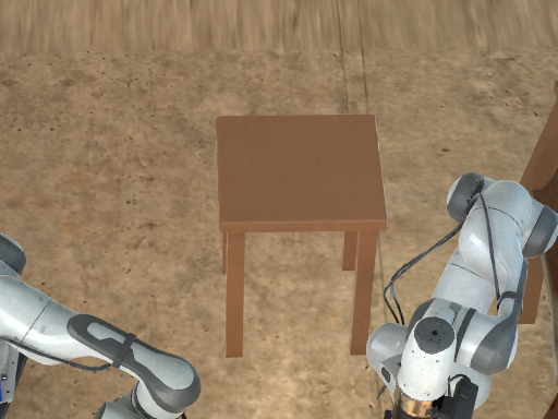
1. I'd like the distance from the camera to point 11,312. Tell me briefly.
The camera is 3.36 m from point 11,312.
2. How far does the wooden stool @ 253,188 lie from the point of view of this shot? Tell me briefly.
Around 3.89 m.
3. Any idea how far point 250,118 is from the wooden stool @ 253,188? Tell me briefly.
About 0.21 m apart.
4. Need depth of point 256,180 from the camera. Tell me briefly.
Somewhere near 3.91 m.
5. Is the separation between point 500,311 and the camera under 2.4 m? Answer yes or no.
no
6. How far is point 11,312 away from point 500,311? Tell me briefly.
Roughly 0.86 m in a straight line.
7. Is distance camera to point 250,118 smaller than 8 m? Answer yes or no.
yes
